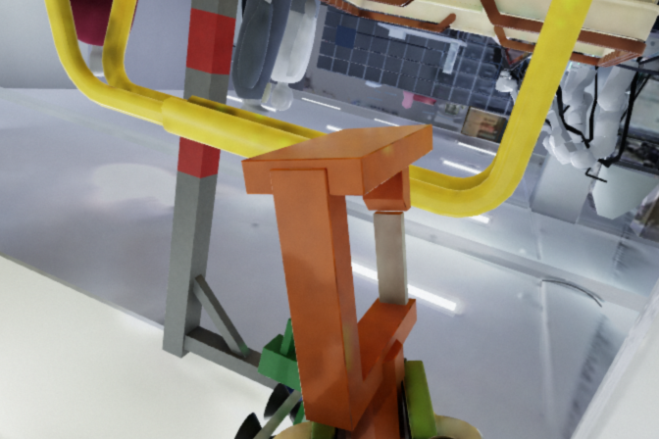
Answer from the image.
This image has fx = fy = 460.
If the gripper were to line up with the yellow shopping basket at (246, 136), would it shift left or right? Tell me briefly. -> Left, as far as I can tell.
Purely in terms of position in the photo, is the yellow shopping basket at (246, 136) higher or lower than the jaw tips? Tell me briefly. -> The yellow shopping basket at (246, 136) is higher in the photo.
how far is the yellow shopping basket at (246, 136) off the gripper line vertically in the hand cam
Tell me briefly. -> Estimate: 76 millimeters up.
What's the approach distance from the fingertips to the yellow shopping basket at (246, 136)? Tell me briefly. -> It's 96 millimeters.
